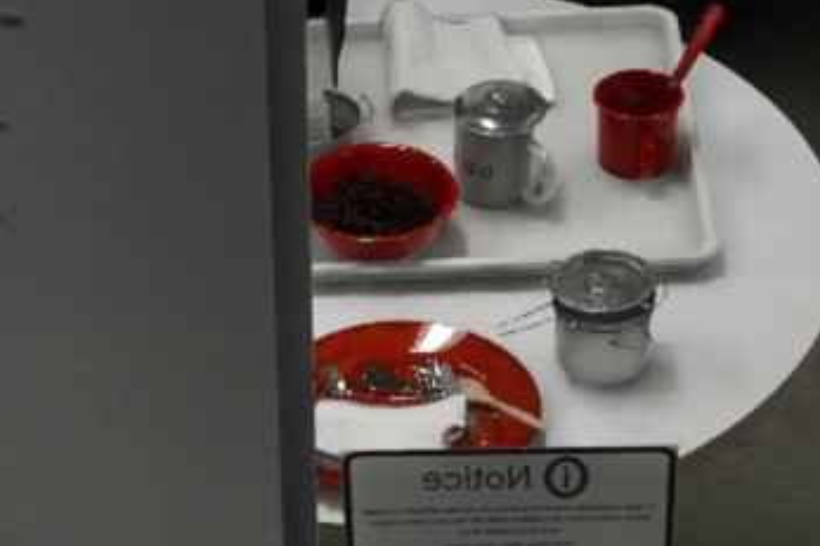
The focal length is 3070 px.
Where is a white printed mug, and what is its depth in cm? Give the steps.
Position in the image: (502, 187)
Edge pixels: (454, 164), (554, 164)
Span in pixels = 554 − 454 = 100 px
Physical span ≈ 10.5 cm
Distance from the camera = focal length × physical span / span in pixels = 3070 × 10.5 / 100 = 322.4 cm
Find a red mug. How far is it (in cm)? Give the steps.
Position in the image: (636, 126)
Edge pixels: (639, 68), (639, 179)
Span in pixels = 179 − 68 = 111 px
Physical span ≈ 11.8 cm
Distance from the camera = focal length × physical span / span in pixels = 3070 × 11.8 / 111 = 326.4 cm
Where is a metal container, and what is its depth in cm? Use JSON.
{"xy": [613, 355], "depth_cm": 286.1}
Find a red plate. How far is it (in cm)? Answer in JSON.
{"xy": [480, 362], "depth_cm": 289.5}
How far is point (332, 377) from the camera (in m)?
2.900
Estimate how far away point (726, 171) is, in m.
3.131
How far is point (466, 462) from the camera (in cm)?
183.2
